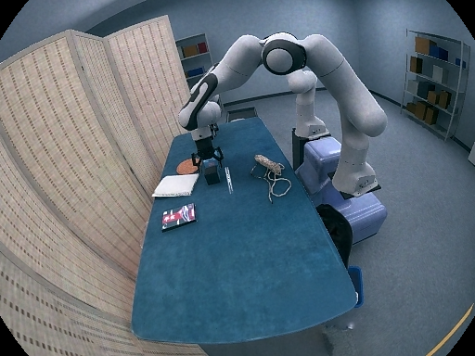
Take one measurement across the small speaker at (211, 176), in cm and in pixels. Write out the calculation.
Real size ≈ 8.6 cm
Endpoints: (209, 166), (214, 184)
Apparent size = √((214 - 209)² + (184 - 166)²) = 19 px
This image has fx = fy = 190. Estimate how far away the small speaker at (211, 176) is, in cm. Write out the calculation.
Depth = focal length · real size / apparent size = 190 · 8.6 / 19 = 86.0 cm
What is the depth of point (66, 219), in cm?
63.1
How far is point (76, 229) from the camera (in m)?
0.684
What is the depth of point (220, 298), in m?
0.480
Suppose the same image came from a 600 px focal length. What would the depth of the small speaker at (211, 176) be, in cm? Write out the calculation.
Depth = focal length · real size / apparent size = 600 · 8.6 / 19 = 271.6 cm
